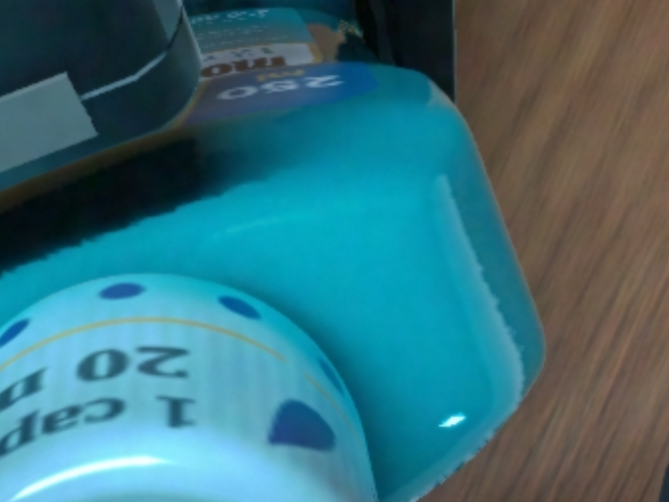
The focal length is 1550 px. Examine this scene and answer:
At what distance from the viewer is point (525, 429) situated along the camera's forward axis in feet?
1.07

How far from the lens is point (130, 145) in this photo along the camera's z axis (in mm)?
138

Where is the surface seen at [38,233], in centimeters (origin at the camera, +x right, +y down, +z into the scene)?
(-2.5, -0.1, 12.9)

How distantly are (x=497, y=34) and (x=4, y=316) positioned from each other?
7.87 inches

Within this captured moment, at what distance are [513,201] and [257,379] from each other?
0.718ft

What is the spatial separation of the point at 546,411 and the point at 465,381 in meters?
0.20

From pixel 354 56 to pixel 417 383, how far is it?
65 mm

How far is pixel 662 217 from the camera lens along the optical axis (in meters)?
0.33

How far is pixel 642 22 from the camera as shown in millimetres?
322

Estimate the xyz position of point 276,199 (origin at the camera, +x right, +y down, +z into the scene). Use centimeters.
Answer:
(-0.5, -0.4, 12.6)

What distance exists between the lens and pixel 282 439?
0.315 ft

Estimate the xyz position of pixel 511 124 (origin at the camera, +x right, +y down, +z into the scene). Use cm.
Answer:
(3.5, -2.5, 31.4)

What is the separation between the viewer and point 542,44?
12.34 inches

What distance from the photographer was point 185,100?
10.0 cm

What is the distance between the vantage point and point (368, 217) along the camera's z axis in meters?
0.13

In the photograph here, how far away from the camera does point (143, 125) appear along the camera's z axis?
0.10 m

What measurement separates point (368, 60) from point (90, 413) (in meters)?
0.10
